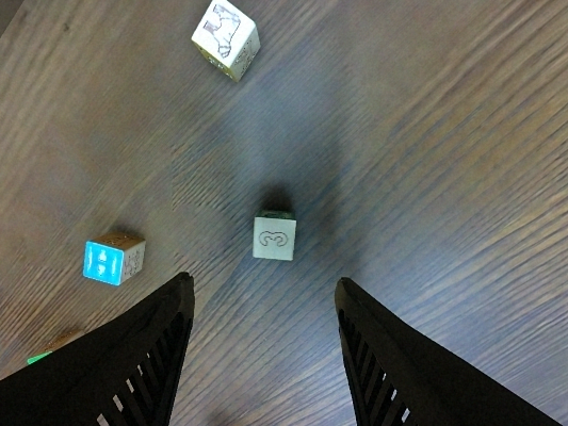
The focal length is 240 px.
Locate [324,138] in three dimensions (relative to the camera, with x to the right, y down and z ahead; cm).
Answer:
(3.0, -5.6, 18.6)

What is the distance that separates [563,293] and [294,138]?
24.4 centimetres

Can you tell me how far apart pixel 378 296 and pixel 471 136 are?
0.458 ft

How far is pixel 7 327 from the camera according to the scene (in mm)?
224

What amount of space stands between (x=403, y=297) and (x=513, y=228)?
0.096m

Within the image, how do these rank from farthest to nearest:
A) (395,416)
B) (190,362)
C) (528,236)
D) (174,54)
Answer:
(190,362)
(528,236)
(174,54)
(395,416)

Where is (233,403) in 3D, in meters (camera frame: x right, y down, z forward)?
(-0.050, 0.187, 0.235)

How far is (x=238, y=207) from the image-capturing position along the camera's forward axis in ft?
0.646

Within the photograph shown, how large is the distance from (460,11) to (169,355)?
0.256 meters

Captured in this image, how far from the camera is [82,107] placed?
183 mm

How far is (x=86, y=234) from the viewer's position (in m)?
0.203

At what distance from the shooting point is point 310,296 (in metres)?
0.211

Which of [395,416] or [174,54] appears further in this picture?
[174,54]

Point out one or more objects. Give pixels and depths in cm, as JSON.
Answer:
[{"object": "cube", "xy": [276, 225], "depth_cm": 16.8}]

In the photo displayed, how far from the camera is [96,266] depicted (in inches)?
6.93

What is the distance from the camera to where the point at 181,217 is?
0.653 feet

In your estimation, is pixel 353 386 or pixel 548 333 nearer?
pixel 353 386

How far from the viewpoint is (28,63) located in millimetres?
177
